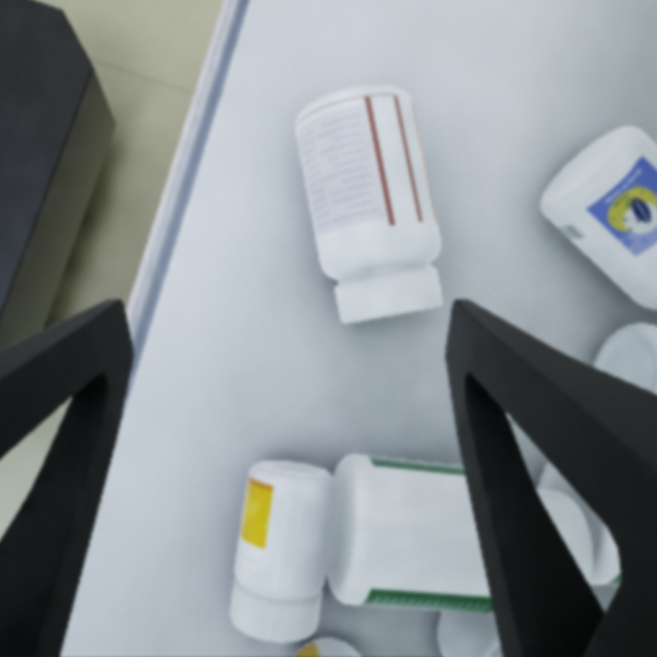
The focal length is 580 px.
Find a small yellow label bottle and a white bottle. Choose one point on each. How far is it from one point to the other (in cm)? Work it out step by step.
Small yellow label bottle: at (302, 502), depth ≈ 20.1 cm
White bottle: at (352, 220), depth ≈ 20.7 cm
Offset across the image ≈ 9.9 cm
Depth offset = 20.7 − 20.1 = 0.6 cm
Total distance = √(offset across the image² + depth offset²) = √(9.9² + 0.6²) = 9.9 cm
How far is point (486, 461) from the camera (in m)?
0.095
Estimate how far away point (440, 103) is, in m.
0.266
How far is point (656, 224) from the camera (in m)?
0.225
